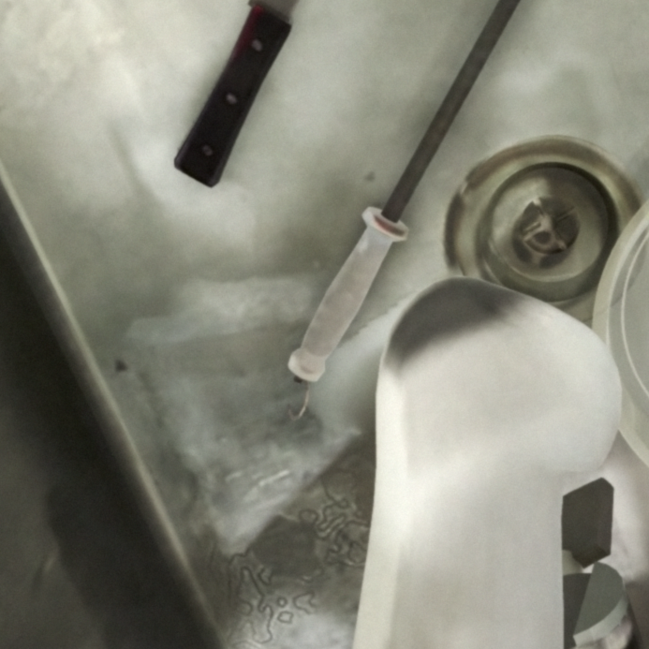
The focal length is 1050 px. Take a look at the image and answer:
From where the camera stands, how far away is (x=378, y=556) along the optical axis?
0.148 meters

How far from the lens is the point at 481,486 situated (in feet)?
0.457

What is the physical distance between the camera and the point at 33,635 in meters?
0.592

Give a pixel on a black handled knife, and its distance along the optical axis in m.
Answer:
(270, 19), 0.632 m

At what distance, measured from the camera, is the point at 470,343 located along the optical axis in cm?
13.8

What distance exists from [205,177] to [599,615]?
1.356 feet

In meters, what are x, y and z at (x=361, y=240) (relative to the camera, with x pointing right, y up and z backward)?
(0.023, 0.052, -0.659)

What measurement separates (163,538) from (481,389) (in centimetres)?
64.1

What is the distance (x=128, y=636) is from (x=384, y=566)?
0.568m

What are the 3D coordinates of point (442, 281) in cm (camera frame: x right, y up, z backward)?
(1.6, 0.6, -14.4)

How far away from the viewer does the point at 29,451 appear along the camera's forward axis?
64.5 cm

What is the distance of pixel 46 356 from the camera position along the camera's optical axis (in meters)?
0.696

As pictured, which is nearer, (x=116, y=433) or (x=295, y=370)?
(x=295, y=370)

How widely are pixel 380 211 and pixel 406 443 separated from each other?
52.6cm

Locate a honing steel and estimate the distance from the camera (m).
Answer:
[343, 292], 0.663 m

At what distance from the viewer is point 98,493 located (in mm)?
698

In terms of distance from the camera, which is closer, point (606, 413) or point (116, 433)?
point (606, 413)

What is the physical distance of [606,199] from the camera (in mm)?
672
